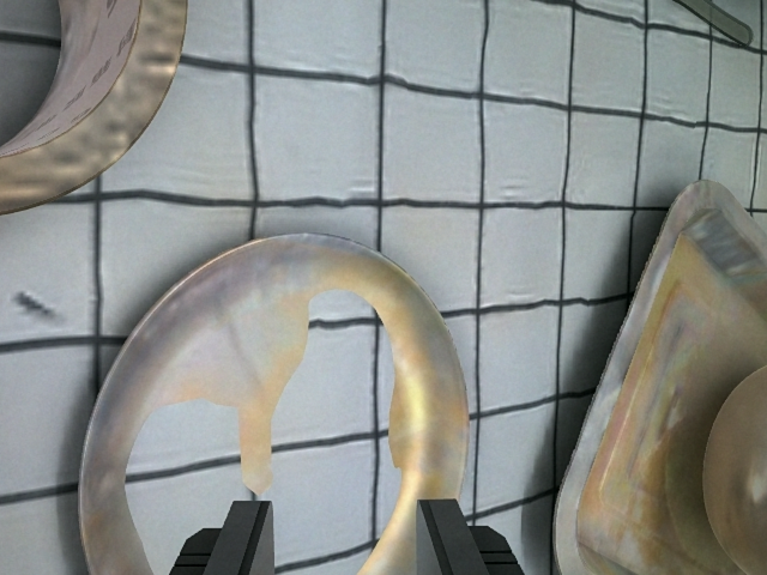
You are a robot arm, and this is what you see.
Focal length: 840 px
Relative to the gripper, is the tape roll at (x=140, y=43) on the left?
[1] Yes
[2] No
1
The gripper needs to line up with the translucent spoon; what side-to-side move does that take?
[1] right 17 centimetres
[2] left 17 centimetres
1
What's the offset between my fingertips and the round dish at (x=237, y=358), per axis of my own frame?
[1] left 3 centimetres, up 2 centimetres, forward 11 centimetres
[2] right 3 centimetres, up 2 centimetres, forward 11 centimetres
1
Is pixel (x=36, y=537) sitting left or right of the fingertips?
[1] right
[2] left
2
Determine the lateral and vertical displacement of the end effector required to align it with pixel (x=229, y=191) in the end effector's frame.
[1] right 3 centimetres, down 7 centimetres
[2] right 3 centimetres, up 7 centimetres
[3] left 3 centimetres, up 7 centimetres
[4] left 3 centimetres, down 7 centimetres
3
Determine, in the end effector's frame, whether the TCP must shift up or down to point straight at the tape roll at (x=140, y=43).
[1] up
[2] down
1
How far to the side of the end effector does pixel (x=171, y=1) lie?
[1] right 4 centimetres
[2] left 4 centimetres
2
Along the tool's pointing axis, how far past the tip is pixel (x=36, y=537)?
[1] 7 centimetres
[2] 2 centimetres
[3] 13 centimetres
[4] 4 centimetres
1
